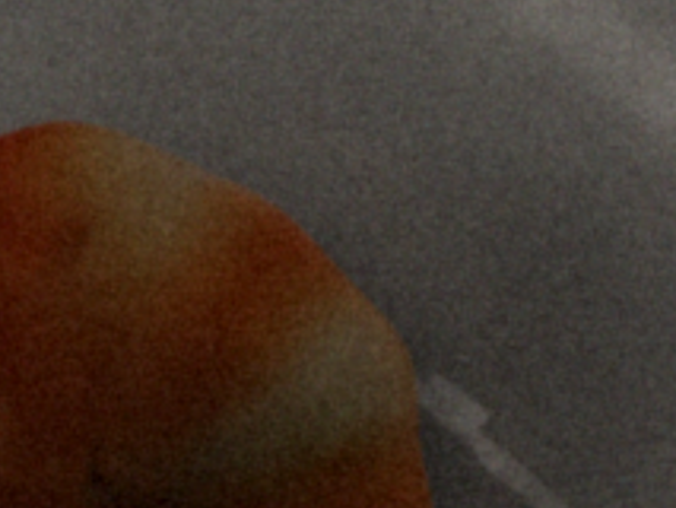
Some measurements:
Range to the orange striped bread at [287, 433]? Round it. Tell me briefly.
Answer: 9 centimetres from the camera.
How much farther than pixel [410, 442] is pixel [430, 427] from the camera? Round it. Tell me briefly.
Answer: Close to 2 centimetres.
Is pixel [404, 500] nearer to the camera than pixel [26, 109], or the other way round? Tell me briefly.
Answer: Pixel [404, 500] is nearer.
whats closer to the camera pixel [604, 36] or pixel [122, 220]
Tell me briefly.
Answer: Pixel [122, 220] is closest.
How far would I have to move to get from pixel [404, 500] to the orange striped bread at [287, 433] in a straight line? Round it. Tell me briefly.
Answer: I get 2 centimetres.
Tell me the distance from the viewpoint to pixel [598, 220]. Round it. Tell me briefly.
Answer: Approximately 14 centimetres.
